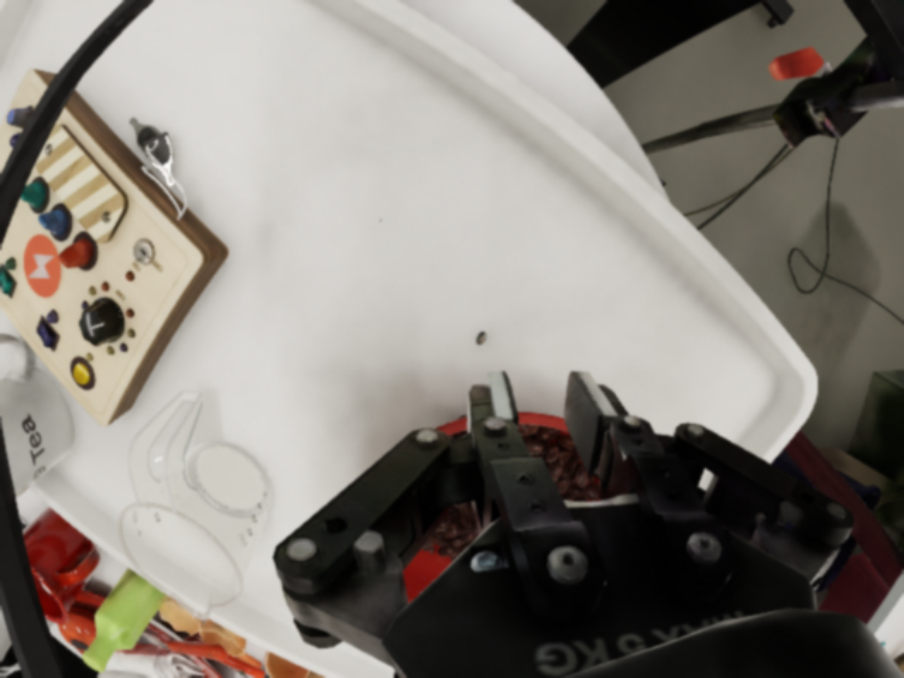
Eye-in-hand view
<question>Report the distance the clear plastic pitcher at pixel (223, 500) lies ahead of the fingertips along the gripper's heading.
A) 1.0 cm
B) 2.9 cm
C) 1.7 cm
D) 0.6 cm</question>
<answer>B) 2.9 cm</answer>
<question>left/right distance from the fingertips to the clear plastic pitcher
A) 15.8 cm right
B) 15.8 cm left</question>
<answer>B) 15.8 cm left</answer>
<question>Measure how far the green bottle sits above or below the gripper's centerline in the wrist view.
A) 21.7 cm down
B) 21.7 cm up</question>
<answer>A) 21.7 cm down</answer>
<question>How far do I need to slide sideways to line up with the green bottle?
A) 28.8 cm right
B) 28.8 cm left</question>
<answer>B) 28.8 cm left</answer>
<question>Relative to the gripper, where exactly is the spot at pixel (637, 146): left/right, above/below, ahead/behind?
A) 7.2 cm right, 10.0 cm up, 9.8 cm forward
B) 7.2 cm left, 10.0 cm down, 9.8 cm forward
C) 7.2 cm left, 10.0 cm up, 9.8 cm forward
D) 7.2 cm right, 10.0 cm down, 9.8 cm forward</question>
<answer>A) 7.2 cm right, 10.0 cm up, 9.8 cm forward</answer>
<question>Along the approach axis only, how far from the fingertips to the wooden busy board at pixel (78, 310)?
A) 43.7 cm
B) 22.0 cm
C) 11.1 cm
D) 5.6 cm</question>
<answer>D) 5.6 cm</answer>
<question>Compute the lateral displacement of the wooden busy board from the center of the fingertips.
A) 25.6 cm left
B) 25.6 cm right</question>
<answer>A) 25.6 cm left</answer>
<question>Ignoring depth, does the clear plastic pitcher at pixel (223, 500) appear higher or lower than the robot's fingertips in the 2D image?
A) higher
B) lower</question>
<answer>B) lower</answer>
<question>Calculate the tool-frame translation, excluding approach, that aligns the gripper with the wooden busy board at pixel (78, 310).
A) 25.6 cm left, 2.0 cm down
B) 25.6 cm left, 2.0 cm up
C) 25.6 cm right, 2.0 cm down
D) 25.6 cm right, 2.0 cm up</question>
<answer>B) 25.6 cm left, 2.0 cm up</answer>
